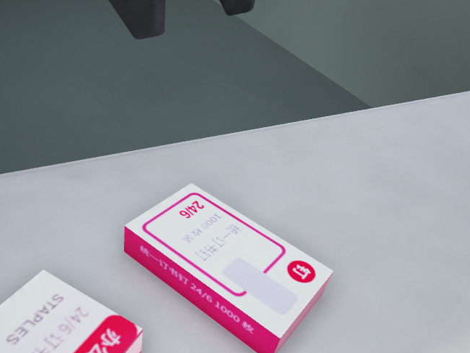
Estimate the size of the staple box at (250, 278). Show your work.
True span ≈ 6.9 cm
Edges: (155, 205), (303, 318)
Span in the image = √((303 - 155)² + (318 - 205)²) = 186 px
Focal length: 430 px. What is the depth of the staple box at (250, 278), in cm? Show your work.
Depth = focal length × true span / span in the image = 430 × 6.9 / 186 = 16.0 cm
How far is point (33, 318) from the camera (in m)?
0.12
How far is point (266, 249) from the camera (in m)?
0.16
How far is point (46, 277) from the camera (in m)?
0.13
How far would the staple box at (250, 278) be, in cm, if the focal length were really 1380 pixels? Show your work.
Depth = focal length × true span / span in the image = 1380 × 6.9 / 186 = 51.2 cm
